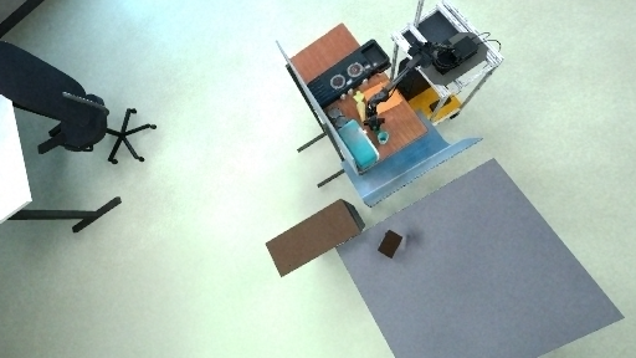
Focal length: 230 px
Prompt: camera to point (349, 114) distance pls
Answer in metres. Roughly is fine.
Response: 1.3 m.

Prompt: What's the range from the camera to the black toy stove near (328, 91)? Answer in metres. Roughly is fine.
Response: 1.3 m.

Prompt: What's the length of the vector from point (323, 75) to the brown box near (388, 244)? Answer in metres. Roughly is fine.
Response: 1.0 m.

Prompt: Which one is deeper in the image, the brown box near (388, 244) or point (396, 113)?
Response: Point (396, 113).

Prompt: So how far away from us is point (323, 75) in this picture? Answer in metres. Roughly is fine.
Response: 1.3 m.

Prompt: Estimate how far from the lens point (427, 101) is. Answer in metres. Roughly is fine.
Response: 1.7 m.

Prompt: Estimate, in the real 3D scene, the distance from point (359, 97) to the black toy stove near (328, 91). Answer in metres. Roughly is fine.
Response: 0.2 m.

Prompt: Which has more distance from the camera: point (359, 97) or point (368, 146)?
Response: Point (359, 97).

